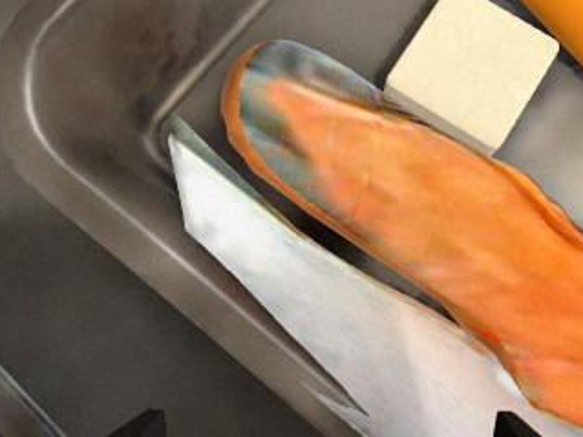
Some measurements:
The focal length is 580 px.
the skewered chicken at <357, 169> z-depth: 6.9 in
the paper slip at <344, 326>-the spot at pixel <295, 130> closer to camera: the paper slip at <344, 326>
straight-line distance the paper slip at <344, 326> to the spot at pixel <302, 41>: 4.0 in
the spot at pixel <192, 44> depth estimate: 7.6 in
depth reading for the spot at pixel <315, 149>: 7.0 in
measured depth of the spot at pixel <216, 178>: 7.2 in
